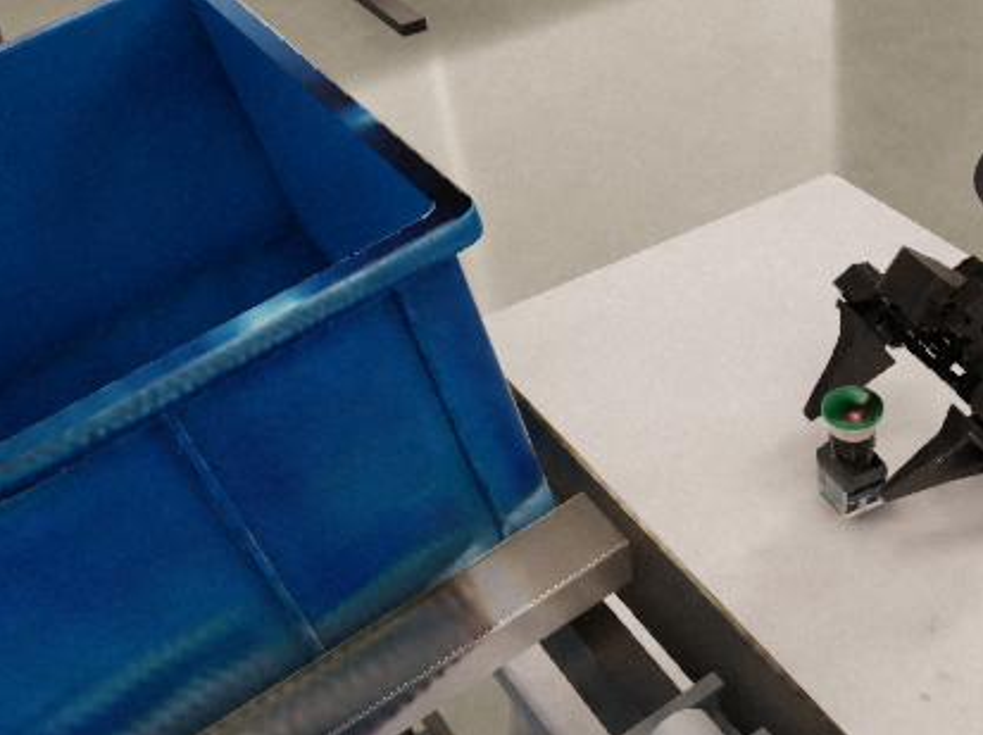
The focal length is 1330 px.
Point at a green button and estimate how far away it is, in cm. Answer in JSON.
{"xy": [843, 460], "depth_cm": 83.8}
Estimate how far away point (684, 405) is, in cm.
96.3
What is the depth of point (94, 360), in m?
0.802
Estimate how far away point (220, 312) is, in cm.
81.1
